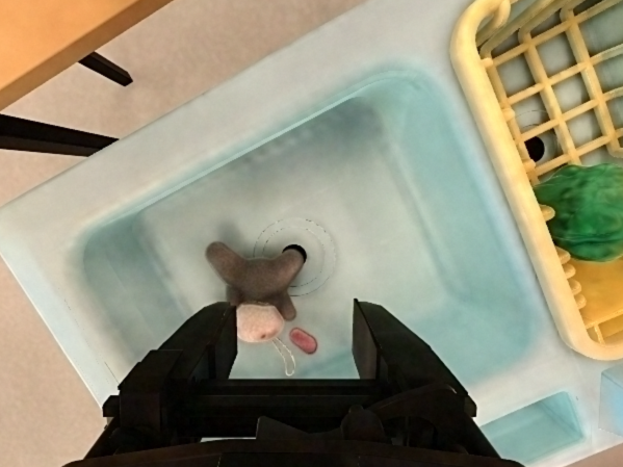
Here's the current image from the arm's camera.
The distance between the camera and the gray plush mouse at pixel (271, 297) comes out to 0.18 metres.
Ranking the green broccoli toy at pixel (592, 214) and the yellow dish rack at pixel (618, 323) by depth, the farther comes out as the yellow dish rack.
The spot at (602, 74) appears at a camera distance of 0.18 metres.
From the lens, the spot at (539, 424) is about 0.19 metres away.
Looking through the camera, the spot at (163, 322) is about 0.18 metres away.
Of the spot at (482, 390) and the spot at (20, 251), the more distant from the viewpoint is the spot at (482, 390).
